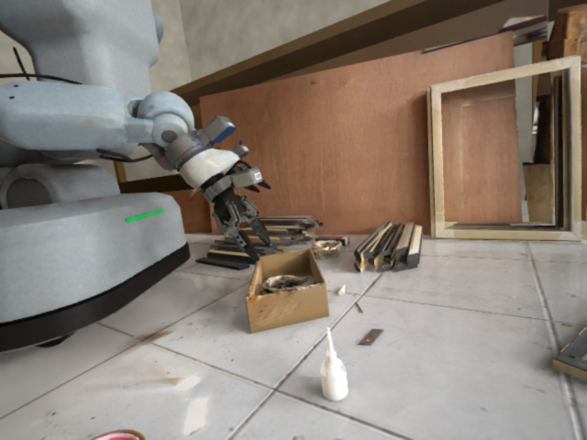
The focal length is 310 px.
How far is the long frame moulding near (415, 244) from where the picture was taken in centimetres? Digits only.
79.8
Using depth, how far is the white glue bottle near (338, 391) from the brown box near (310, 303) in centimetres? Digits only.
20.2
What's the camera's distance to the brown box near (310, 303) in centimetres? Digits only.
55.1
From the camera, how far is the white glue bottle near (338, 391) in centimetres? Digits only.
35.6
